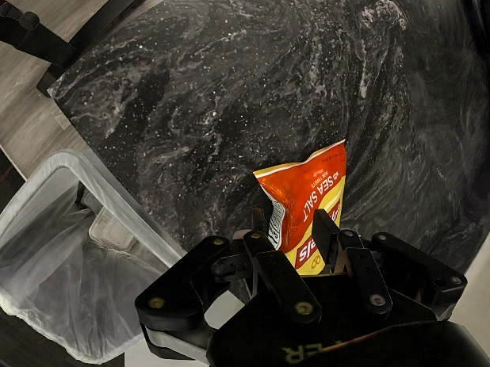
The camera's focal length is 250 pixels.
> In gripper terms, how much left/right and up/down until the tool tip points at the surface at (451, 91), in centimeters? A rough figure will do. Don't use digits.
Thirty-four centimetres to the right; fifteen centimetres up
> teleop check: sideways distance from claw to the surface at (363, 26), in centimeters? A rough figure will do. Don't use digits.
Ten centimetres to the right
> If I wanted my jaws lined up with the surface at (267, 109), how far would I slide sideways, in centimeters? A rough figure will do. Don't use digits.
One centimetre to the left
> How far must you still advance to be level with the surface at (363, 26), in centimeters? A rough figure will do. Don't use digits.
Ten centimetres
